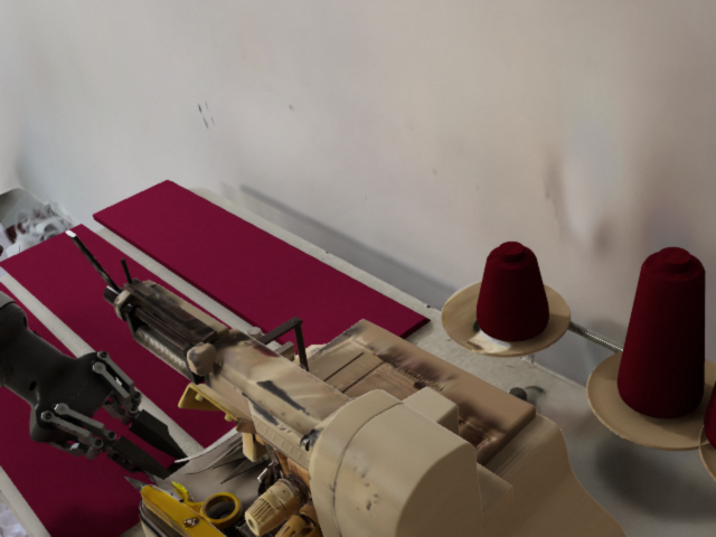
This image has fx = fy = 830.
Q1. Is the tension knob seen at (270,506) less than 700 millimeters out from the lens? Yes or no?
A1. Yes.

Q2. Is point (360,291) less than 500 millimeters out from the lens? Yes or no?
A2. No.

Q3. Is the red thread cone seen at (666,275) less than 300 millimeters out from the lens? Yes or no?
A3. No.

Q4. Is point (379,436) less than 600 millimeters out from the lens? Yes or no?
A4. Yes.

Q5. Is the yellow thread snips seen at (160,496) less than 290 millimeters out from the lens? Yes or no?
A5. No.

